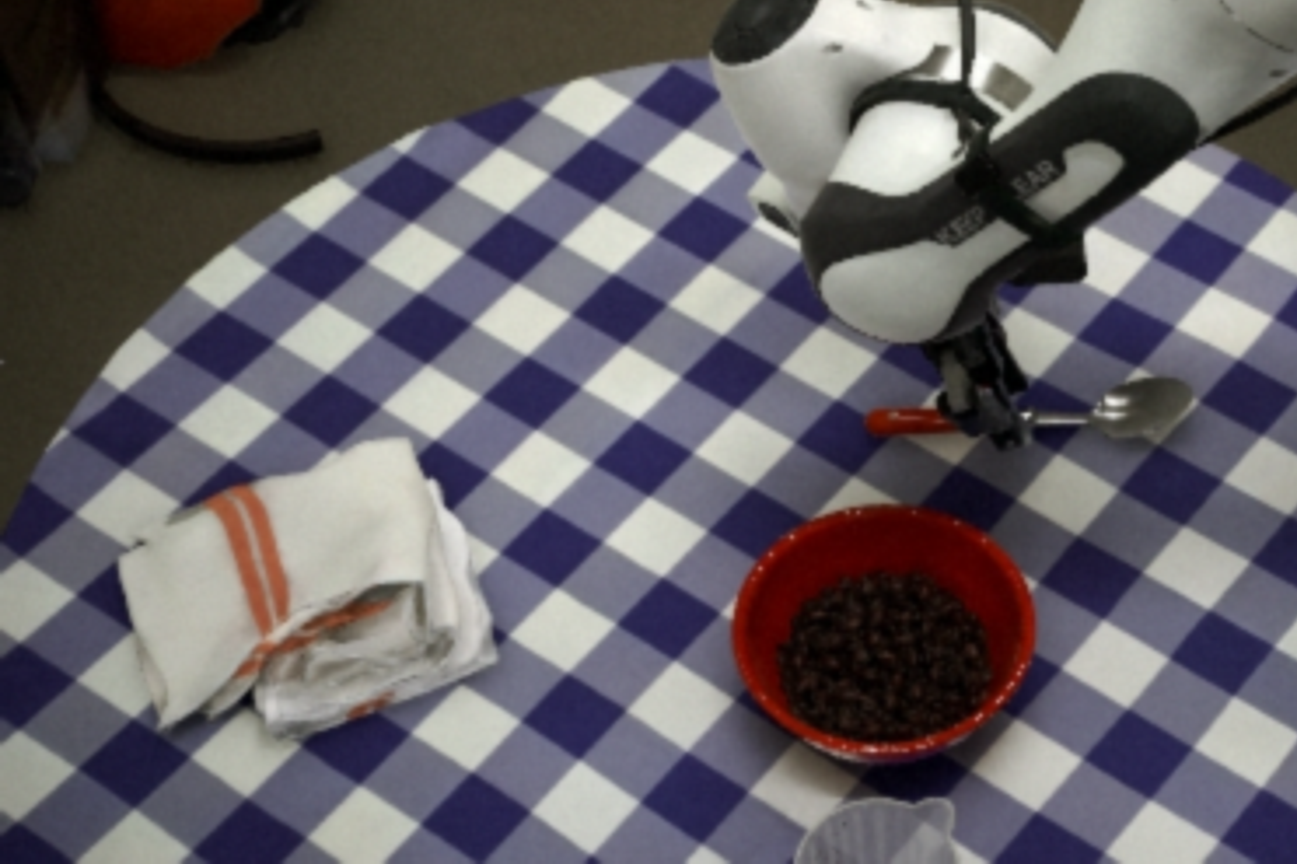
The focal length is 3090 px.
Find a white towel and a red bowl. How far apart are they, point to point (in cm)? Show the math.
White towel: at (323, 638), depth ≈ 169.3 cm
Red bowl: at (763, 589), depth ≈ 169.4 cm
Difference across the image ≈ 24.3 cm
Depth difference = 169.4 − 169.3 = 0.1 cm
Distance = √(difference across the image² + depth difference²) = √(24.3² + 0.1²) = 24.3 cm
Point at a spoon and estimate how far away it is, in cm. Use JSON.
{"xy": [1172, 397], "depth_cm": 181.6}
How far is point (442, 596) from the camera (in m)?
1.711
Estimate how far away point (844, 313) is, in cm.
152.1
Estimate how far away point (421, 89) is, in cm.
306.4
